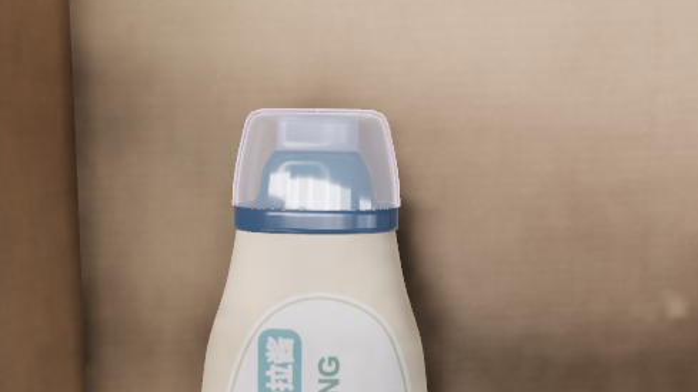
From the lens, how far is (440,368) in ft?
0.89

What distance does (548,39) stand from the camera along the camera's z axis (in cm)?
26.3

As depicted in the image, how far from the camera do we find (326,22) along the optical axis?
0.853 feet

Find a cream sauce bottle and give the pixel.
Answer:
[319,344]

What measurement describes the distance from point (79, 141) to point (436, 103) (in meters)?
0.12

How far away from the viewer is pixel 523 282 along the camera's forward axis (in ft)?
0.89

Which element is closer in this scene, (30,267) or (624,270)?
(30,267)

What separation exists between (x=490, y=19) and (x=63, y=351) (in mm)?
174

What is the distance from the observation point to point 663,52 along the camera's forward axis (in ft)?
0.87

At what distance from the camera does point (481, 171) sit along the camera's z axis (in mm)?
266

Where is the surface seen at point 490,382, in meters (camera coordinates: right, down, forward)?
(0.049, 0.065, 0.273)

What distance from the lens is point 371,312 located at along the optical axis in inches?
9.17

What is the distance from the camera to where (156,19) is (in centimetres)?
25.8

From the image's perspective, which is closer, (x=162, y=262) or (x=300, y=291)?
(x=300, y=291)

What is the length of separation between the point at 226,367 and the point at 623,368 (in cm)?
13.9

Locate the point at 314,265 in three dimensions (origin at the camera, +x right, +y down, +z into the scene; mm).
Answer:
(-10, 21, 230)

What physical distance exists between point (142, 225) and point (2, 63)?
74mm
